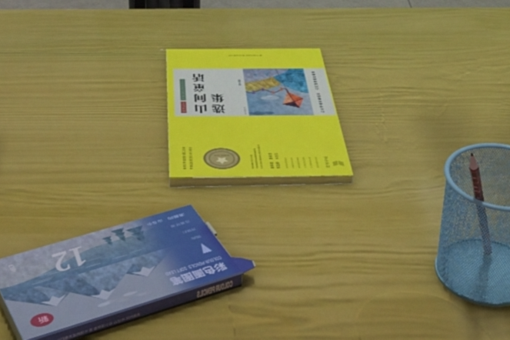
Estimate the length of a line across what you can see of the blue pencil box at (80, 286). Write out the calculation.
Real size: about 18.8 cm
Edge pixels: (2, 309), (223, 246)
Size in pixels = sqrt((223 - 2)^2 + (309 - 246)^2) = 230 px
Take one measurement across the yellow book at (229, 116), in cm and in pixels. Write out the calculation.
Real size: about 17.1 cm
Edge pixels: (167, 118), (337, 115)
Size in pixels = sqrt((337 - 167)^2 + (118 - 115)^2) = 170 px
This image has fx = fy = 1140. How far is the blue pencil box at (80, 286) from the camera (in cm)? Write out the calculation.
Distance = focal length * real size / size in pixels = 1140 * 18.8 / 230 = 93.2 cm
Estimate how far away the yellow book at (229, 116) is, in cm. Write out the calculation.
Distance = focal length * real size / size in pixels = 1140 * 17.1 / 170 = 114.7 cm
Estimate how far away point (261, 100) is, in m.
1.165
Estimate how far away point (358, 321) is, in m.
0.901
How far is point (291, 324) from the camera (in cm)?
89.7
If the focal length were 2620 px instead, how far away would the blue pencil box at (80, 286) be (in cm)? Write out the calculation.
Distance = focal length * real size / size in pixels = 2620 * 18.8 / 230 = 214.2 cm
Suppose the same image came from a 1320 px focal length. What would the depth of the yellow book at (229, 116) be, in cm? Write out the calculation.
Distance = focal length * real size / size in pixels = 1320 * 17.1 / 170 = 132.8 cm
